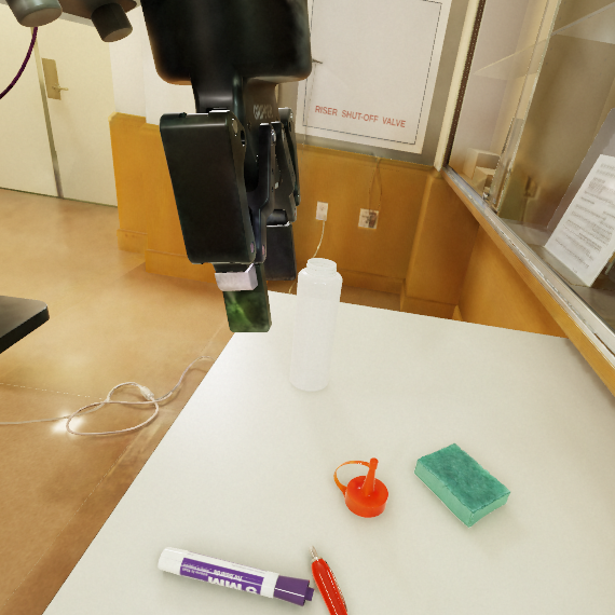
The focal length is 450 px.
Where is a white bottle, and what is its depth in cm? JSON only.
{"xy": [317, 298], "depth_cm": 52.4}
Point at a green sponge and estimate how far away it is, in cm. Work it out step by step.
Location: (451, 478)
Edges: (432, 453), (491, 512)
Span in pixels = √((491 − 432)² + (512 − 453)²) = 83 px
Actual span ≈ 8.2 cm
Depth = focal length × actual span ÷ span in pixels = 450 × 8.2 ÷ 83 = 44.5 cm
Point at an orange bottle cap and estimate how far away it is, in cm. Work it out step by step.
Location: (365, 497)
Edges: (353, 460), (371, 517)
Span in pixels = √((371 − 353)² + (517 − 460)²) = 60 px
Actual span ≈ 5.5 cm
Depth = focal length × actual span ÷ span in pixels = 450 × 5.5 ÷ 60 = 41.2 cm
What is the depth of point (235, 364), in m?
0.625
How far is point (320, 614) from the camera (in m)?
0.341
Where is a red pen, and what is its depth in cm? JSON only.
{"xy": [333, 607], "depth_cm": 33.5}
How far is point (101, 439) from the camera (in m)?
1.523
